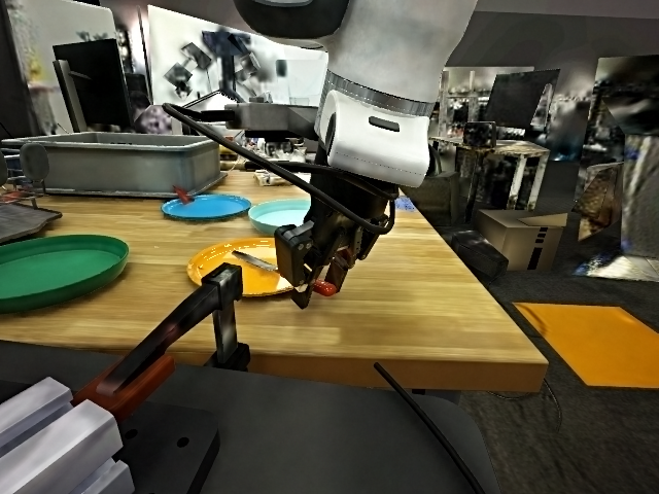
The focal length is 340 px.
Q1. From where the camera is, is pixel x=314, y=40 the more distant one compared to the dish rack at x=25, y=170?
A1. no

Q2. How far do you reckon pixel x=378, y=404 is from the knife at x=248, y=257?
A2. 12.7 inches

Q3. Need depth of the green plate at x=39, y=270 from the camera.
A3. 17.0 inches

